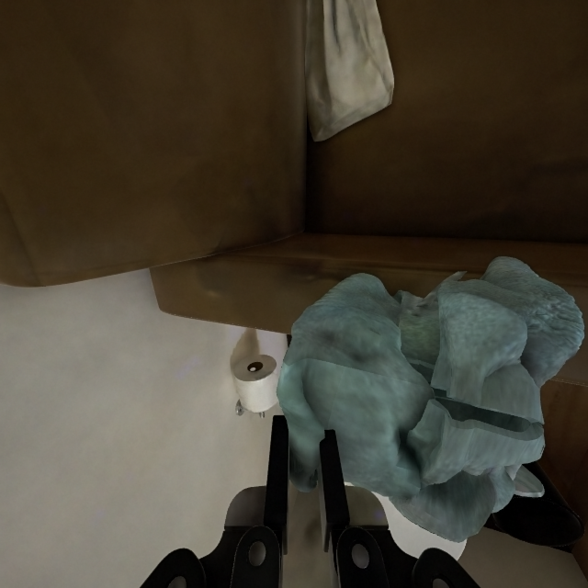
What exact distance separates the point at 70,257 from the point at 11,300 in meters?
0.154

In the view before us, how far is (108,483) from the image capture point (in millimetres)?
356

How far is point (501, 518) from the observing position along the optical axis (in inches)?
33.68

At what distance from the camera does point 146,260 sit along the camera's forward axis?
23.4 centimetres

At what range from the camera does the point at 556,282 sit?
0.613ft

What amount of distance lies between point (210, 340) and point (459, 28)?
692mm

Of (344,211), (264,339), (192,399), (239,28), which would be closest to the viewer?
(239,28)

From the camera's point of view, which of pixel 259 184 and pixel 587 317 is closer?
pixel 587 317

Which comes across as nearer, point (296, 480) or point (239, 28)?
point (296, 480)

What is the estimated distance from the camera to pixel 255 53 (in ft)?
0.818

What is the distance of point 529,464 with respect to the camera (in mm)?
845

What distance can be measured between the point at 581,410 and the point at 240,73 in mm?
1432

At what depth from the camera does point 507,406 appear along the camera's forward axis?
0.074 meters

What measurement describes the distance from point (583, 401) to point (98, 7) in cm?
149.2

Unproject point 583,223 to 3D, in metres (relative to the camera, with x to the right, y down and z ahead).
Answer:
(0.427, -0.104, 0.335)

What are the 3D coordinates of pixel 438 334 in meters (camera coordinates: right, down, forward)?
(0.083, 0.023, 0.130)

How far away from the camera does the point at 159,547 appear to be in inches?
17.41
